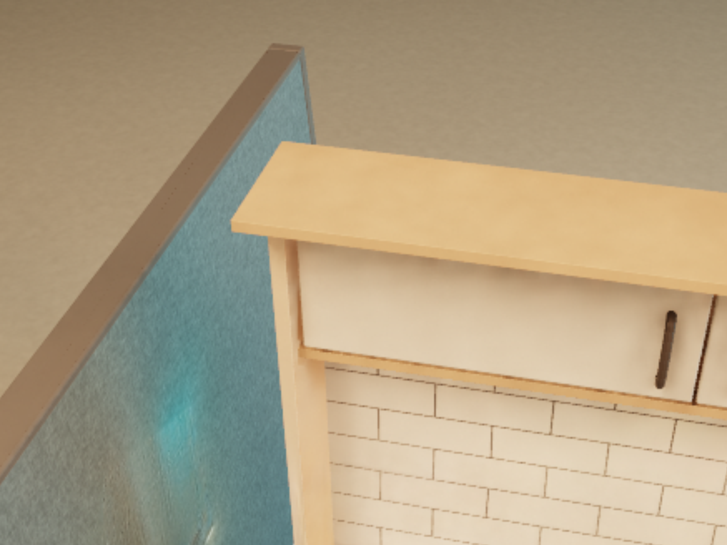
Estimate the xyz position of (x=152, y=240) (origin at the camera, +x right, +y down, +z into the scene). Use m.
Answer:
(-0.204, -0.031, 1.152)

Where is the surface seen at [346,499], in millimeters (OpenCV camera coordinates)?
(-16, 210, 1075)

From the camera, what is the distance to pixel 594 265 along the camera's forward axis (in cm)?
73.8

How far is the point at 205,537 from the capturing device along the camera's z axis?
1.30m

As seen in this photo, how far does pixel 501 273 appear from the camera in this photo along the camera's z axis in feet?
2.67

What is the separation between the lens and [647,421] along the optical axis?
3.062 ft

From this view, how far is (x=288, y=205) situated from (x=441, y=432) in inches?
11.48

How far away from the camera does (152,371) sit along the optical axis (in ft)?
3.75

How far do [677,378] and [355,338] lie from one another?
0.24 meters

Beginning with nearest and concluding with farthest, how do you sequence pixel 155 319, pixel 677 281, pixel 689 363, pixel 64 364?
pixel 677 281
pixel 689 363
pixel 64 364
pixel 155 319

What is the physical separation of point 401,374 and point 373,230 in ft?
0.75

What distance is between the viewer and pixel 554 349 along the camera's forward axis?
83.8 centimetres

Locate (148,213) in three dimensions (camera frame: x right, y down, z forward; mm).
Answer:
(-214, -58, 1192)

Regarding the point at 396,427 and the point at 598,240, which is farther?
the point at 396,427

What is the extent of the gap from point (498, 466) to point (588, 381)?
0.610 ft

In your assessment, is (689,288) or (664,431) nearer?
(689,288)

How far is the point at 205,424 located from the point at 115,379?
0.23 metres

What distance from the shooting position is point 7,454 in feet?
2.98

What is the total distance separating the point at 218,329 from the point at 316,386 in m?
0.35

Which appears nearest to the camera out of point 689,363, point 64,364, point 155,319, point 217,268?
point 689,363

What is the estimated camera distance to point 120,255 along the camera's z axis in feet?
3.71

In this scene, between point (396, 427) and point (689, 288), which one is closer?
point (689, 288)

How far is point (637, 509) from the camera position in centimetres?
99.0
